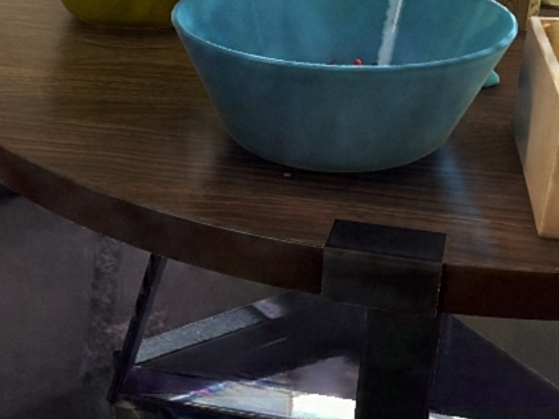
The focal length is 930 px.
**Depth estimate for the point at 343,336, please. [feet] Number only.**
3.5

**Is the gap between the camera and the point at 165,322 smaller than 2.3 ft?**
no

**I'm trying to tell which is farther from the camera, the point at 280,41 or the point at 276,291.**
point at 276,291

**Which is nearer in depth, the point at 531,118 or the blue bowl @ 399,27?**
point at 531,118

**Camera distance of the point at 80,277, in feet? Number only.**
5.3

**Between the point at 80,277 and the blue bowl @ 399,27, how far is it, in feet? Number only.**
3.8

**is the point at 82,338 closer than 8 ft to the camera**
yes

**Give an estimate of the distance between the point at 280,41 and the point at 276,291. [feet] Number only.**
3.6

